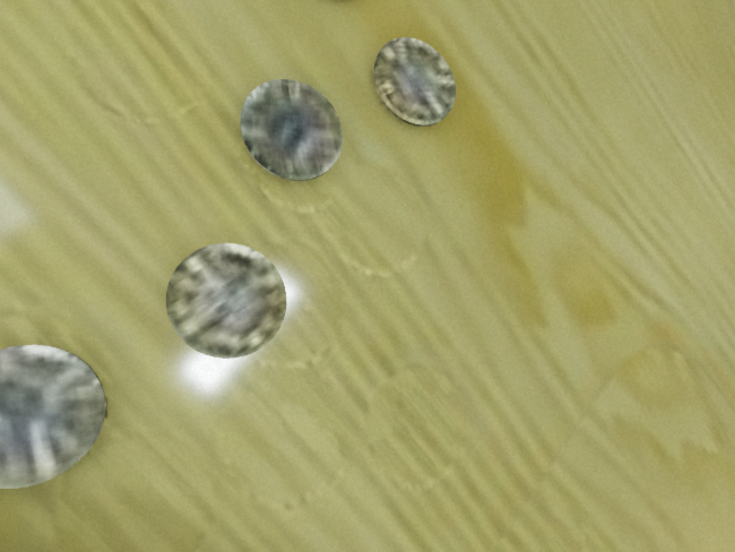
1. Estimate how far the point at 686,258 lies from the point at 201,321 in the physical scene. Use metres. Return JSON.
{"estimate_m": 0.164}
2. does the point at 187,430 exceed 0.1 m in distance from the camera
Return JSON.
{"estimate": false}
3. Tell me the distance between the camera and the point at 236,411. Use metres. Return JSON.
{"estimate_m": 0.071}
